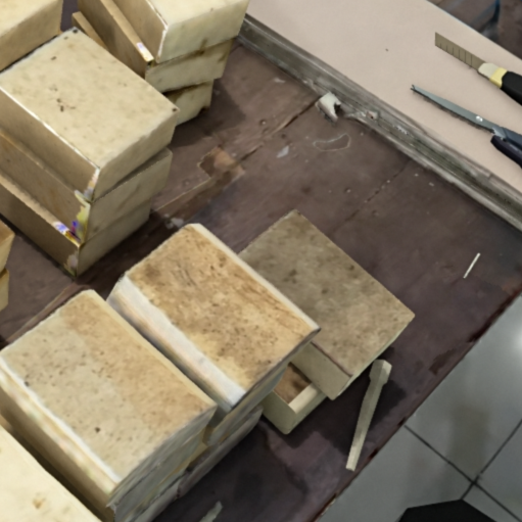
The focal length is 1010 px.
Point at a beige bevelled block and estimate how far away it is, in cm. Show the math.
Position in the image: (67, 374)
Endpoints: (31, 326), (164, 459)
Size in the image = sqrt((164 - 31)^2 + (459 - 326)^2) = 188 px
True size: about 12.8 cm
Depth = focal length * true size / size in the image = 1010 * 12.8 / 188 = 68.8 cm
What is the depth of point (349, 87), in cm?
107.0
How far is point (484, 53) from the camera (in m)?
1.117
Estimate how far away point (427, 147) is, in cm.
106.7
